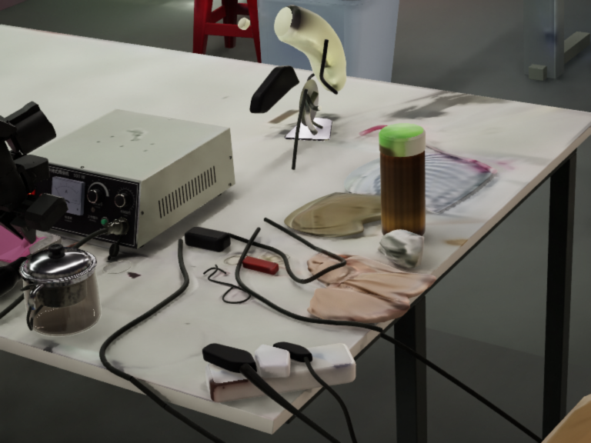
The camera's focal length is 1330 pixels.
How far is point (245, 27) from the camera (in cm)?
245.3
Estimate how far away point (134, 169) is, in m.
2.20
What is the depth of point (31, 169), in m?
2.10
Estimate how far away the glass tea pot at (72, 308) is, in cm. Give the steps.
True size ≈ 10.8 cm
Opposite edges: (26, 309), (99, 299)
Apparent size = √((99 − 26)² + (309 − 299)²) = 74 px
Depth = focal length × true size ÷ apparent size = 1330 × 10.8 ÷ 74 = 194.1 cm
